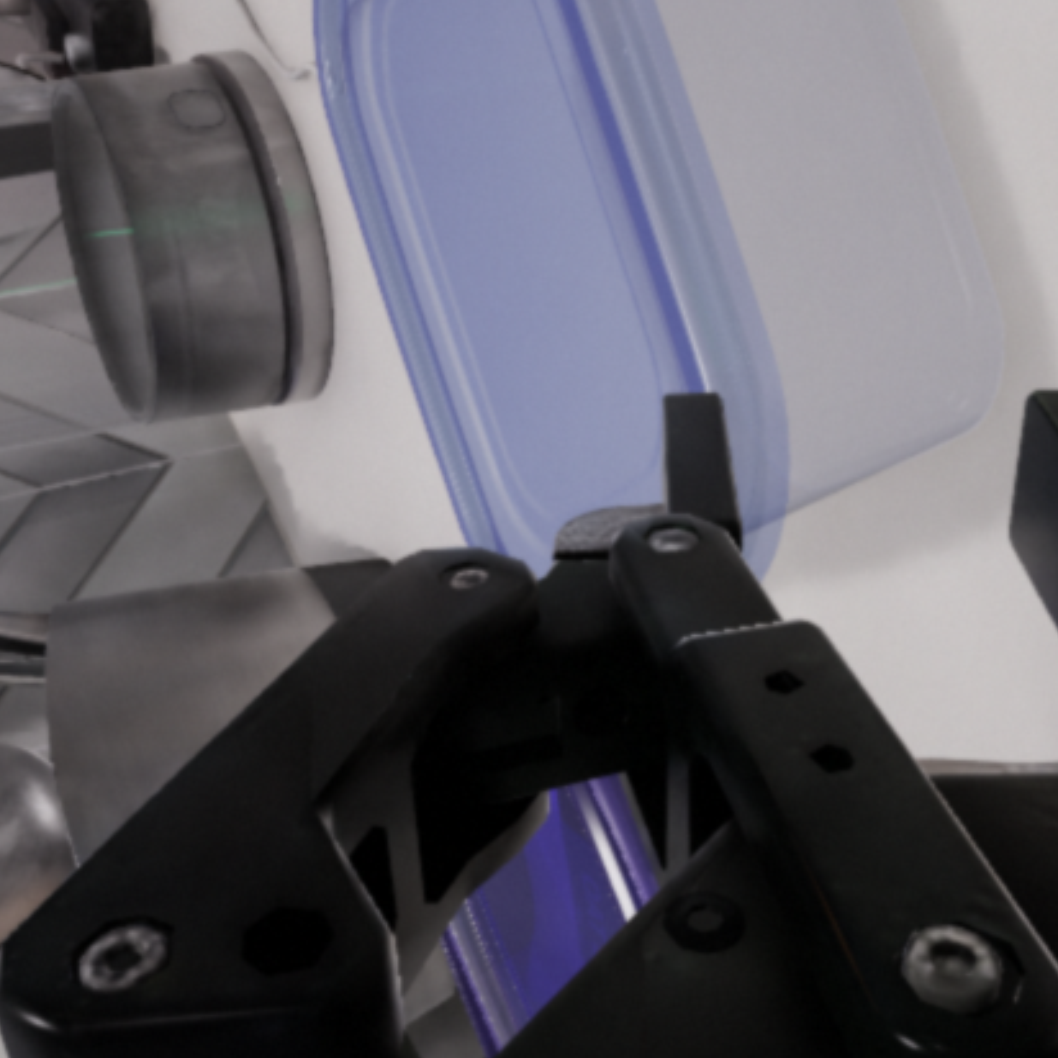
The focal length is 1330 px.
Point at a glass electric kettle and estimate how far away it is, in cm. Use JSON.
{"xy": [70, 242], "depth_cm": 50.1}
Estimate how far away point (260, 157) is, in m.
0.54
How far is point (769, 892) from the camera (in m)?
0.09
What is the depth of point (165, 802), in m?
0.09
